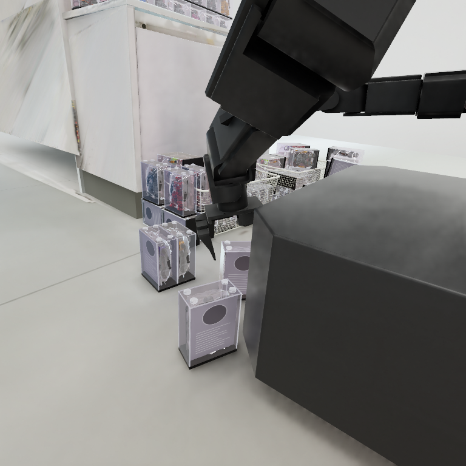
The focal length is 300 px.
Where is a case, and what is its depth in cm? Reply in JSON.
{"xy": [216, 302], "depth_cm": 43.0}
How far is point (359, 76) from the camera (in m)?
0.216
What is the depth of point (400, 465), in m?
0.307
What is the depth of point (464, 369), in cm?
24.5
